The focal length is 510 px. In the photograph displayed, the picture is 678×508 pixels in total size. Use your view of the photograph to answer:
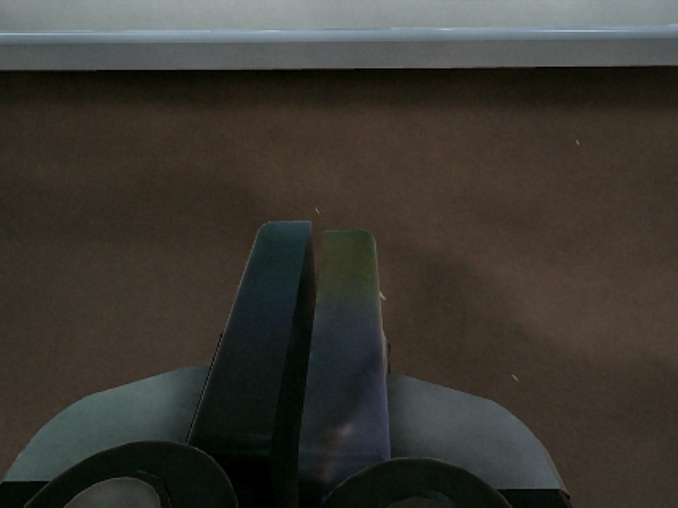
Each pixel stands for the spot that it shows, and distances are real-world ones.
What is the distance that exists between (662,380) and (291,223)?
102mm

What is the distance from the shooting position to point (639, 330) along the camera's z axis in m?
0.12

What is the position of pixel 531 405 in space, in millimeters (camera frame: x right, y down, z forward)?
(44, 35, 117)

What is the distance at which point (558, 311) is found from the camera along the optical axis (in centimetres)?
11.8

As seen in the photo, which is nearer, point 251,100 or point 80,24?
point 80,24

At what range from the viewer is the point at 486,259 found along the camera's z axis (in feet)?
0.39

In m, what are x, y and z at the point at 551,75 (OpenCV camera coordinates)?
(0.052, -0.044, 0.124)

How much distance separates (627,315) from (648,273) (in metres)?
0.01

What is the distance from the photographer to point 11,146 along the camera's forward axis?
0.12m

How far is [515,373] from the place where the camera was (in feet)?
0.39

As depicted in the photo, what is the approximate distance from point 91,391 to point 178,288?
30mm

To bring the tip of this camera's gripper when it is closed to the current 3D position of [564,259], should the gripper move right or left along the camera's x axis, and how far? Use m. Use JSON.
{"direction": "right", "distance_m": 0.057}

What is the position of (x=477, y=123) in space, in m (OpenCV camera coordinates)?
(0.034, -0.032, 0.123)

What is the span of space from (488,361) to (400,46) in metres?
0.07

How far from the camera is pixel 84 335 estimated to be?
0.12 meters

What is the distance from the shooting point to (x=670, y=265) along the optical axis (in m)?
0.12

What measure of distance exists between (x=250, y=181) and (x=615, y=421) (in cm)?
10.2

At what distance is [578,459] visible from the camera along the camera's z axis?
115mm

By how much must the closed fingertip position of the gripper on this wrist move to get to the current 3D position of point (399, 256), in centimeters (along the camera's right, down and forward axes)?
(1.8, -0.4, 5.0)

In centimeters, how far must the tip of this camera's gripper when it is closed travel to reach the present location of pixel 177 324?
6.1

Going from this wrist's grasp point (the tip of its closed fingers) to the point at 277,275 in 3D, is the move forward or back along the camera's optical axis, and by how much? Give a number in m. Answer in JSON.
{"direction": "back", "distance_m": 0.018}

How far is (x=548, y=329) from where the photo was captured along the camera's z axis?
0.387 feet

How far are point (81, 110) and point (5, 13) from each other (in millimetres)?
25
